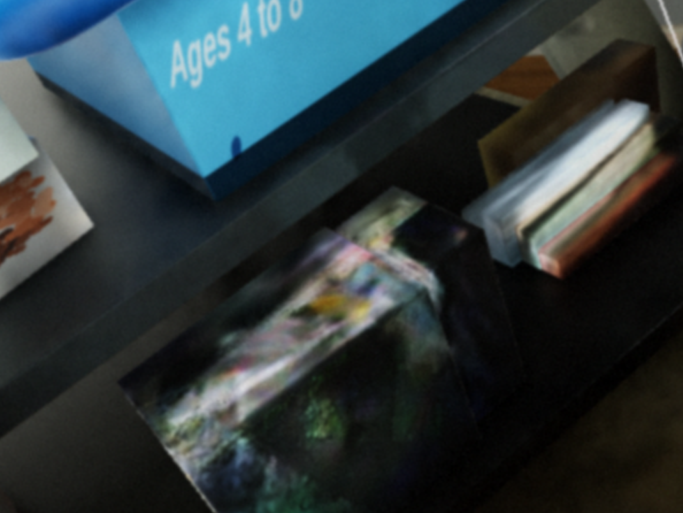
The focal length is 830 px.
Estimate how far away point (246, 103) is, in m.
0.350
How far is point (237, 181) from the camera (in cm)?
36.4
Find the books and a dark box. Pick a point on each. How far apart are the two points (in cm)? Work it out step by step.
Books: pixel (609, 137), depth ≈ 56.0 cm
Dark box: pixel (315, 354), depth ≈ 39.3 cm
Offset in the image plane ≈ 24.6 cm
Depth offset = 56.0 - 39.3 = 16.7 cm
Straight-line distance = √(offset in the image plane² + depth offset²) = √(24.6² + 16.7²) = 29.7 cm
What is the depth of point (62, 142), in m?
0.477
